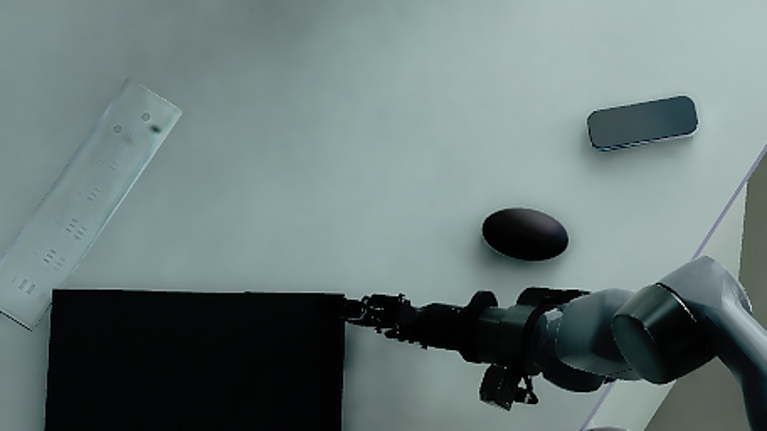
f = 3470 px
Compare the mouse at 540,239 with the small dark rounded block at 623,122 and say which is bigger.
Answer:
The small dark rounded block.
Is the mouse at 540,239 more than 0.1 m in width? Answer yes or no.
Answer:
No.
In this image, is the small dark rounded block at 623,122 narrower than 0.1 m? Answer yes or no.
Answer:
Yes.
